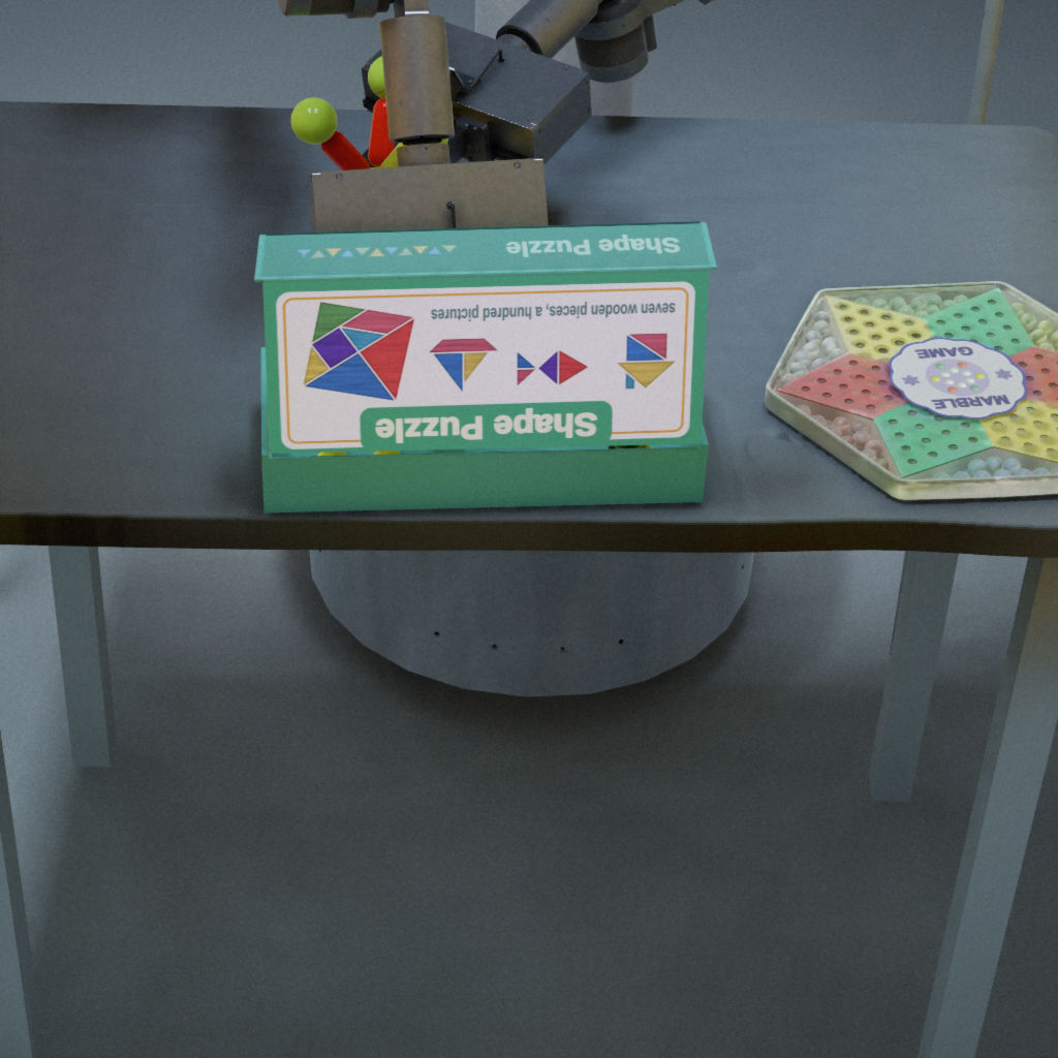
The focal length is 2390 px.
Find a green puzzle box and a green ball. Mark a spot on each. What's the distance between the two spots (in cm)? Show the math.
Green puzzle box: at (504, 414), depth ≈ 163.6 cm
Green ball: at (308, 118), depth ≈ 176.1 cm
Difference in the image plane ≈ 26.8 cm
Depth difference = 176.1 - 163.6 = 12.5 cm
Distance = sqrt(difference in the image plane^2 + depth difference^2) = sqrt(26.8^2 + 12.5^2) = 29.6 cm
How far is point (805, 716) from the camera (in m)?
2.61
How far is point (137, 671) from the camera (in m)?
2.62
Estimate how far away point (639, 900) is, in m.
2.39
